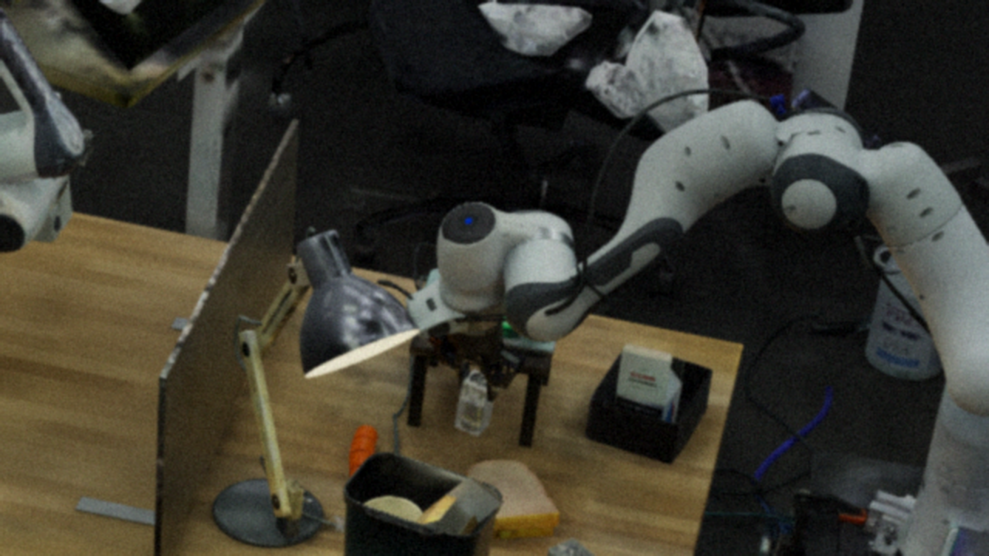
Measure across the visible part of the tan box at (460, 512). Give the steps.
True span: about 5.7 cm
Opposite edges: (446, 494), (474, 529)
Span in the image = sqrt((474 - 446)^2 + (529 - 494)^2) = 45 px
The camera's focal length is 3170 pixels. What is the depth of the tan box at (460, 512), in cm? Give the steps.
Distance = focal length * true span / span in the image = 3170 * 5.7 / 45 = 401.5 cm
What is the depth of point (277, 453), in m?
4.182
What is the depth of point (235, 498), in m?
4.281
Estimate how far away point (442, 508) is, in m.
4.024
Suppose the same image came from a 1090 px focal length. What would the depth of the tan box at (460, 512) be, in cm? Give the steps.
Distance = focal length * true span / span in the image = 1090 * 5.7 / 45 = 138.1 cm
